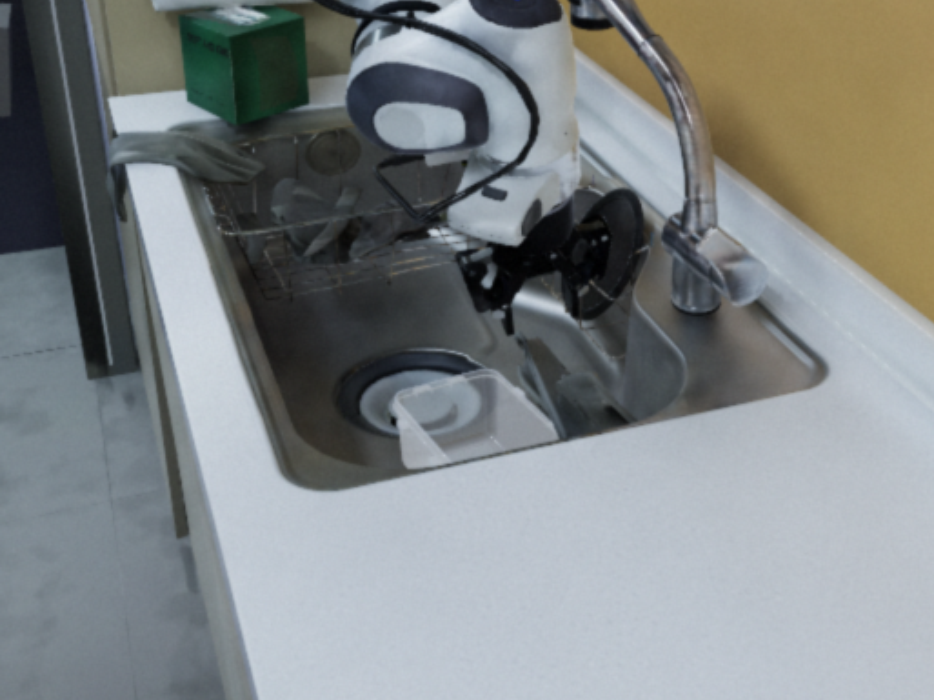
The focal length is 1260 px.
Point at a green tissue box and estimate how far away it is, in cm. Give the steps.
Position in the image: (266, 80)
Edge pixels: (183, 68), (307, 61)
Size in the image = √((307 - 183)² + (68 - 61)²) = 124 px
Physical size ≈ 16.4 cm
Depth = focal length · physical size / size in the image = 1260 · 16.4 / 124 = 166.6 cm
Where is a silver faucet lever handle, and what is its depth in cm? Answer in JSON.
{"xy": [747, 271], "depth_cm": 115.9}
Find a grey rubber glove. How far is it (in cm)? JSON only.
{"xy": [229, 170], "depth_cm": 156.8}
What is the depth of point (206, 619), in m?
2.041
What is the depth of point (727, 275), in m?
1.146
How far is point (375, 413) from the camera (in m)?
1.458
